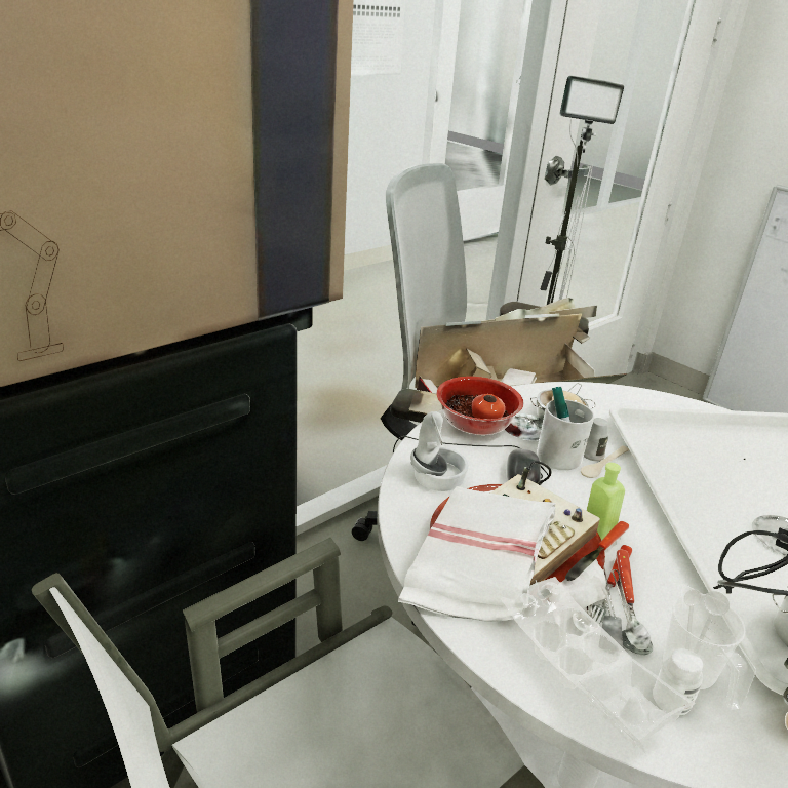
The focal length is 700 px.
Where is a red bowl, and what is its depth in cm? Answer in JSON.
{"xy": [480, 384], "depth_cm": 138.0}
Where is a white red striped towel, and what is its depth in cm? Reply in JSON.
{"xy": [498, 550], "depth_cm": 93.1}
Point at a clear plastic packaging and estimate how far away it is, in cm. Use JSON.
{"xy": [552, 631], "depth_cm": 87.6}
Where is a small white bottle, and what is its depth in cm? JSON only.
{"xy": [676, 683], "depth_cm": 78.5}
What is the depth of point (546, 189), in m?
2.20
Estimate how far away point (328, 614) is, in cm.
125.3
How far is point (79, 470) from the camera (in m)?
1.05
